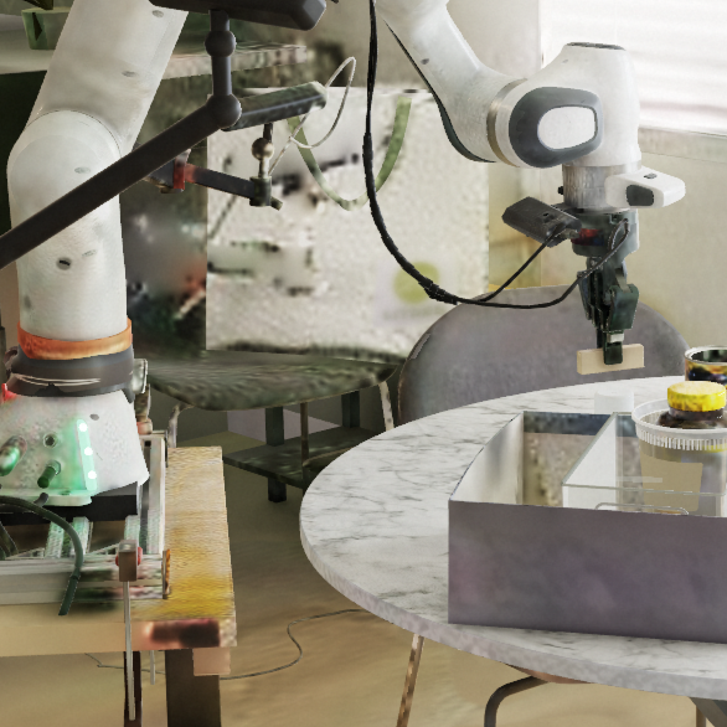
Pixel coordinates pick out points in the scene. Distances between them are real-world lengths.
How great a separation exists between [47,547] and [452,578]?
44.2 cm

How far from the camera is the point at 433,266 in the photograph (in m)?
4.184

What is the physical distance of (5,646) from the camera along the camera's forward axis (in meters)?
2.240

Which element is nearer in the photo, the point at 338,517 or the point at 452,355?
the point at 338,517

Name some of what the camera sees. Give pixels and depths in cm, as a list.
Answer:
- open rectangular box (508, 499): 237.3 cm

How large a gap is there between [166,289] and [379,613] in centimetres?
237.7

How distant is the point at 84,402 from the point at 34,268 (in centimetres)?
14.7

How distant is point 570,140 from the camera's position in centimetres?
255.3

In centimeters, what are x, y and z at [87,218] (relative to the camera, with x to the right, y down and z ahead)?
(-27.1, -14.2, 235.4)

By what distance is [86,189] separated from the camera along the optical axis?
1809 mm

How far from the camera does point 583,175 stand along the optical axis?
260.8cm

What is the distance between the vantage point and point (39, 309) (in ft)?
7.993

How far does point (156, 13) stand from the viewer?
2.373 metres

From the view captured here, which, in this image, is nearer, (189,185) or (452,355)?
(452,355)

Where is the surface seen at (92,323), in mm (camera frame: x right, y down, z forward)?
(-276, -41, 2438)

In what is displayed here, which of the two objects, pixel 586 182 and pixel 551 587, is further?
pixel 586 182

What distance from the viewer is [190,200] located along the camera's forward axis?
454.4cm

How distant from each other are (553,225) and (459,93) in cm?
19.1
